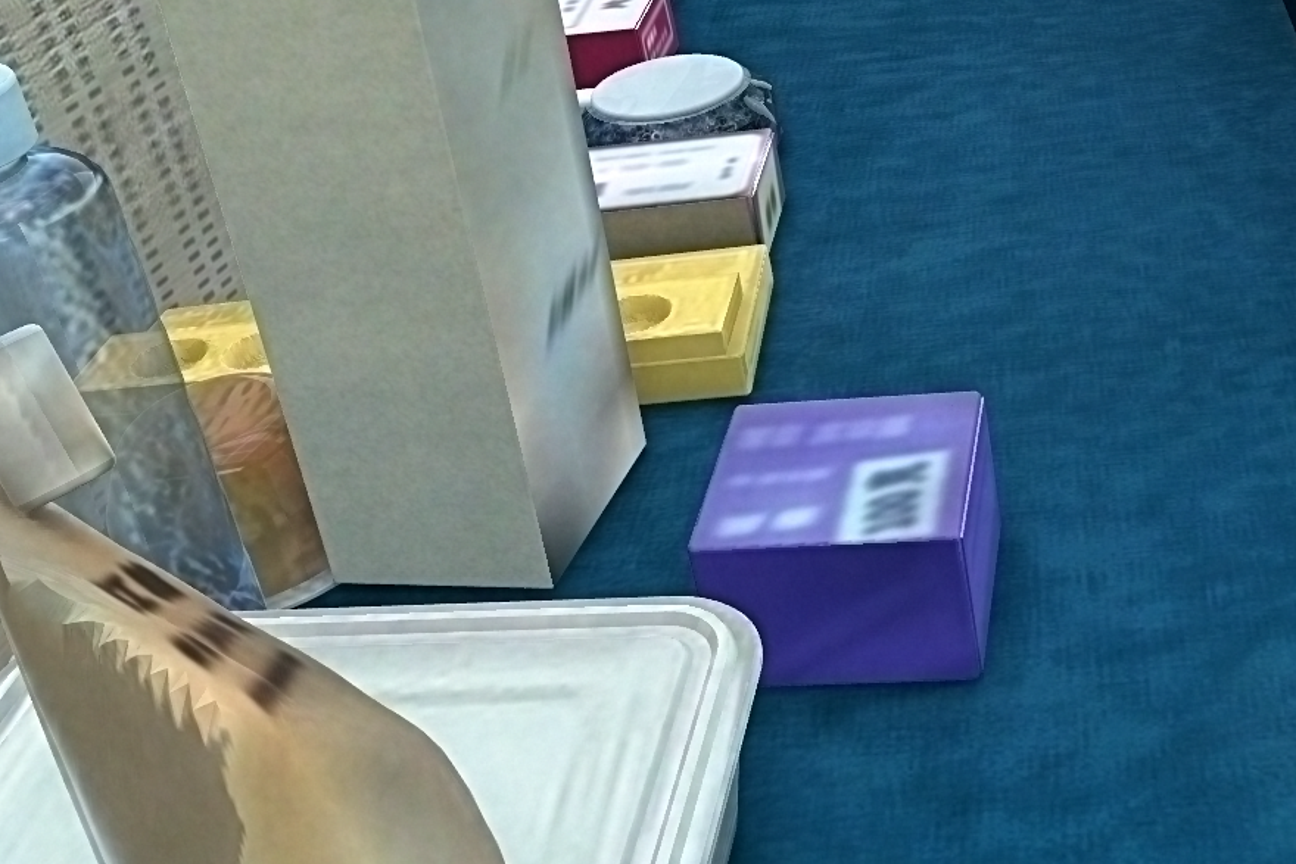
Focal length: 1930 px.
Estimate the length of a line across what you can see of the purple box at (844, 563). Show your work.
Actual span ≈ 7.8 cm
Endpoints: (838, 399), (850, 684)
Apparent span = √((850 - 838)² + (684 - 399)²) = 285 px
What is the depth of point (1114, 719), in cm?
46.5
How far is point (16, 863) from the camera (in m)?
0.390
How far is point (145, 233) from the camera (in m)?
1.421
